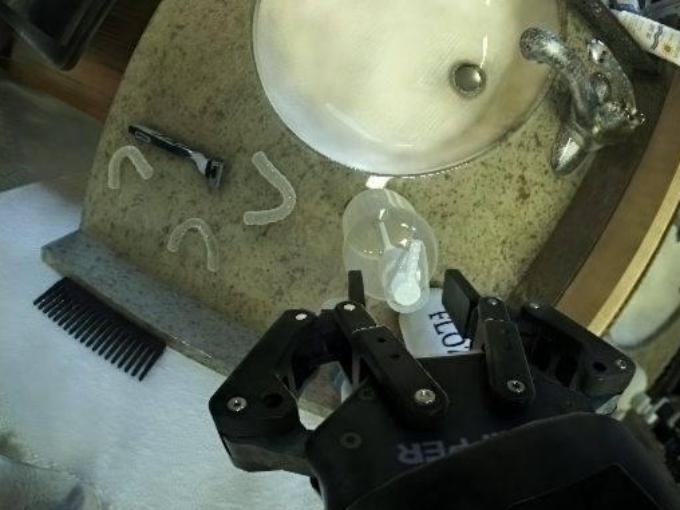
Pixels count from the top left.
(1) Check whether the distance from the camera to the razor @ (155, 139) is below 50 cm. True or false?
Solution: true
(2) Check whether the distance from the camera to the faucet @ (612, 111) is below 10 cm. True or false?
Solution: false
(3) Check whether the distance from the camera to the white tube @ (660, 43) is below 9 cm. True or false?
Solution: false
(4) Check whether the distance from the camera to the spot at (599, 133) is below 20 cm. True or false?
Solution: false
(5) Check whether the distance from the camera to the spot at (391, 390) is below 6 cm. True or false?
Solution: false
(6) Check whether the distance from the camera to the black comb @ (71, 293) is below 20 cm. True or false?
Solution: false
